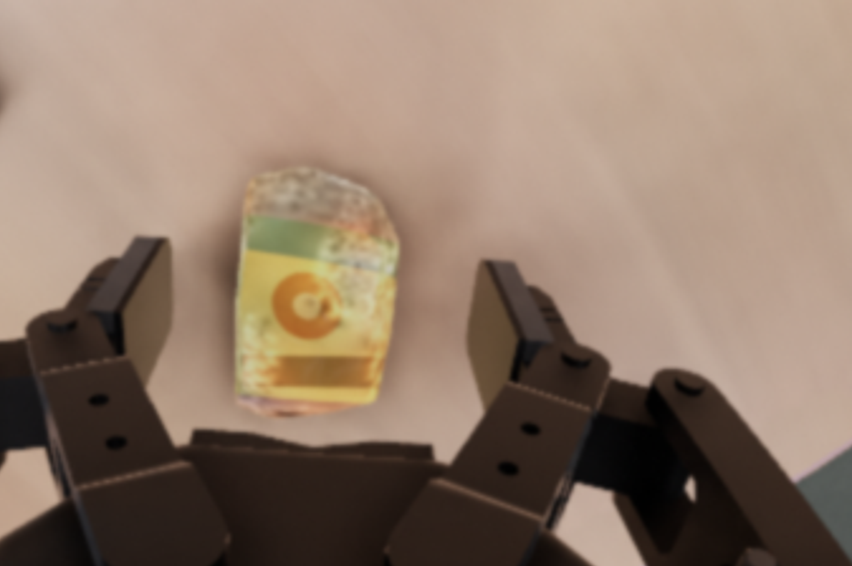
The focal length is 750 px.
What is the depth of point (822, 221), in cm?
16.3
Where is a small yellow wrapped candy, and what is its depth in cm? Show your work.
Location: (342, 251)
Opposite edges: (237, 288), (394, 301)
Apparent size = √((394 - 237)² + (301 - 288)²) = 158 px
Real size ≈ 3.6 cm
Distance = focal length · real size / apparent size = 750 · 3.6 / 158 = 17.1 cm
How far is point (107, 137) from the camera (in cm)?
16.0
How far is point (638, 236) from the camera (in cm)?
16.9
